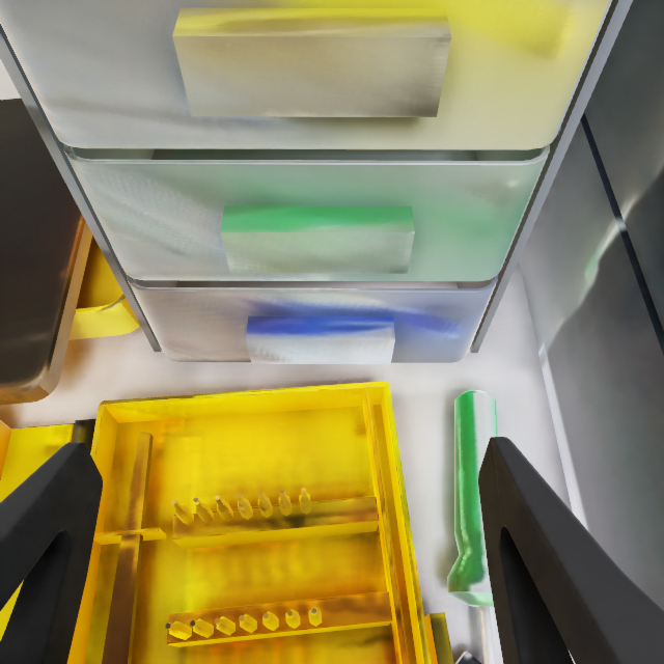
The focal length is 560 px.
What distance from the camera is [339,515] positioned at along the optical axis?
18.5 cm

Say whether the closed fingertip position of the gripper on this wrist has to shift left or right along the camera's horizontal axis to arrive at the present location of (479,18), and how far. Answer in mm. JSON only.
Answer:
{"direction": "right", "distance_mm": 39}

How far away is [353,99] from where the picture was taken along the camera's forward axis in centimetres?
11.6

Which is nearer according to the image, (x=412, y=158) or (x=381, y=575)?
(x=381, y=575)

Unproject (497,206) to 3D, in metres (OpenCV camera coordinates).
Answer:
(0.047, -0.035, 0.157)

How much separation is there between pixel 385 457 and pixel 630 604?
14.8 centimetres

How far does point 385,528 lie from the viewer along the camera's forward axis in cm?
18.3

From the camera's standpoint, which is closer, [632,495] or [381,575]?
[632,495]

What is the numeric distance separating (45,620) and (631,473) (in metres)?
0.151

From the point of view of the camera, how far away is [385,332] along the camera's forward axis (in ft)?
0.651

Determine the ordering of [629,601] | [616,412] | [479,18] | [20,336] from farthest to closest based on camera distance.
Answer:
[20,336] > [616,412] > [479,18] > [629,601]

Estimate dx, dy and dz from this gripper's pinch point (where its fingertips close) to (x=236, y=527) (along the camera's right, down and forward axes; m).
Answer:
(-0.023, 0.040, 0.076)

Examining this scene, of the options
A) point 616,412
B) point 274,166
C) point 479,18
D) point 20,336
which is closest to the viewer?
point 479,18

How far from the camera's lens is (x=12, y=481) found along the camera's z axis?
0.664 ft

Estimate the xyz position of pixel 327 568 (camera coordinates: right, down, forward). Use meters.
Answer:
(-0.002, 0.081, 0.191)

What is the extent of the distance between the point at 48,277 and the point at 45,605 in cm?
15.3

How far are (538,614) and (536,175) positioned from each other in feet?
0.357

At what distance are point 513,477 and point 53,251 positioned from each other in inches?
7.99

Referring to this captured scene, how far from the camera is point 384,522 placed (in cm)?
18.4

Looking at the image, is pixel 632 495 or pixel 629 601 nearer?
pixel 629 601

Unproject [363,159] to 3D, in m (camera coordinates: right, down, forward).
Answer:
(0.012, -0.067, 0.216)

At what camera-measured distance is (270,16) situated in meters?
0.109

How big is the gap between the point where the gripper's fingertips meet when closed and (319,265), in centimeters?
7.2

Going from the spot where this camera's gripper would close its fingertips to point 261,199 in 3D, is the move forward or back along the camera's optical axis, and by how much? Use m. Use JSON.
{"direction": "forward", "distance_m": 0.048}

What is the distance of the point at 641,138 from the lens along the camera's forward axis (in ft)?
0.506

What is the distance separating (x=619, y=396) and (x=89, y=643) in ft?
0.602

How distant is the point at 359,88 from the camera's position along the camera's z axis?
114 mm
